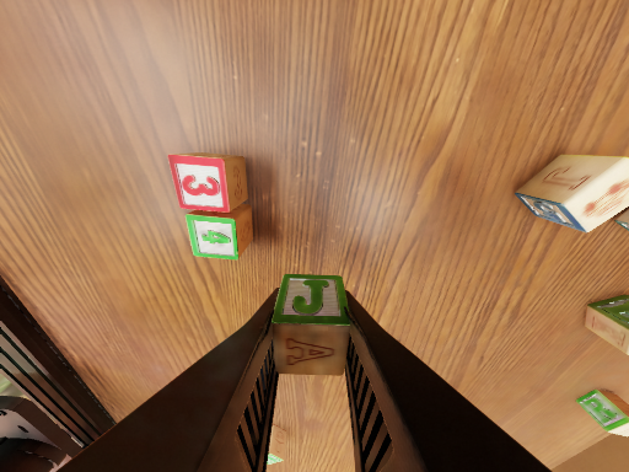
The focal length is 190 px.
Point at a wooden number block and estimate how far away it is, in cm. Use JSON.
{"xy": [207, 170], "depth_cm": 9.9}
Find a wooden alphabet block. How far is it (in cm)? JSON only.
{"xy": [300, 314], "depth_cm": 7.1}
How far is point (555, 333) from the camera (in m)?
0.19
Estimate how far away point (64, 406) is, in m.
0.24
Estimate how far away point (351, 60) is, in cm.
10.1
